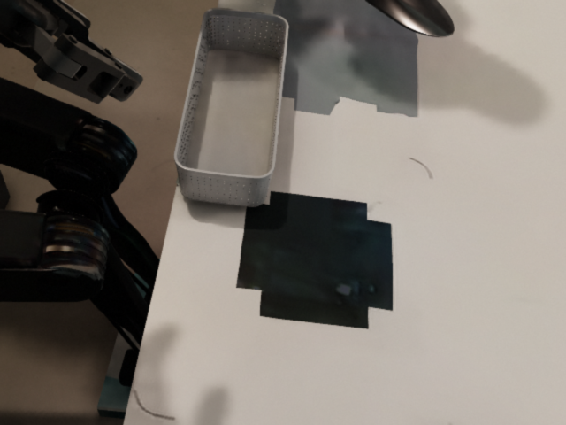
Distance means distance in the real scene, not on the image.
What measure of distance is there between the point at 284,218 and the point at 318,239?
0.04 meters

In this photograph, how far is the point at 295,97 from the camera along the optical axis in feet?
2.73

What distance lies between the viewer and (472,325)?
0.68 meters

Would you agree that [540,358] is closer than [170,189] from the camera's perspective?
Yes

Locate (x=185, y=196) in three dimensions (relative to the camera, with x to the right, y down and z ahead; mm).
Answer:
(-101, -17, 726)

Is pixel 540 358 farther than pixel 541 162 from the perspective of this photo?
No

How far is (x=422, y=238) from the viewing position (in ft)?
2.40

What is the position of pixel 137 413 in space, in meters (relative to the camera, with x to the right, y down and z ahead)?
(-0.124, 0.172, 0.600)

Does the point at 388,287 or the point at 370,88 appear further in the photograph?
the point at 370,88

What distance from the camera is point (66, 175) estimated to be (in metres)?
1.03

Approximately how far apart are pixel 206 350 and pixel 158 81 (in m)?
1.34

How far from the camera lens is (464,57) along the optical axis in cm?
90.2

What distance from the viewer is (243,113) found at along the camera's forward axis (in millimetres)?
804

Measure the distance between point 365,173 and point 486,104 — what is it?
0.20 metres

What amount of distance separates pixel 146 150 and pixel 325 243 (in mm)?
1096

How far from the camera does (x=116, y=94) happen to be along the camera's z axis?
44.3 centimetres

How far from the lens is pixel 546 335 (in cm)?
68.2
